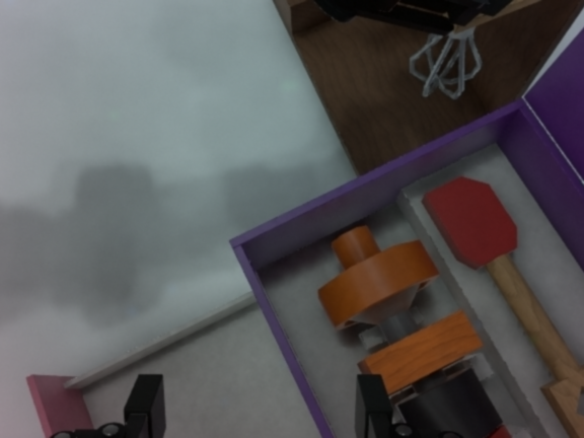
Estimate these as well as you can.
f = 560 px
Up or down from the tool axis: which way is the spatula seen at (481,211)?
Up.

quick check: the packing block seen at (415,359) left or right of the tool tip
Right.

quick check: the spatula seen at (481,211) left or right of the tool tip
Right.

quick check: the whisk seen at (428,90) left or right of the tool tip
Right.

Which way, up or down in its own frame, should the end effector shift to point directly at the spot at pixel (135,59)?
Up.

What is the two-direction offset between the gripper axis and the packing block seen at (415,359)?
Right by 5.9 cm, down by 2.1 cm.

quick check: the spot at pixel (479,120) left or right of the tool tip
Right.

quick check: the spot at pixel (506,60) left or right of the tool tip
Right.

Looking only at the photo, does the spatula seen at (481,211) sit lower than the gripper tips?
No.

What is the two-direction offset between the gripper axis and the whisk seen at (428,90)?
Right by 8.6 cm, up by 7.6 cm.

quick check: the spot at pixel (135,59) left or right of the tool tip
Left.

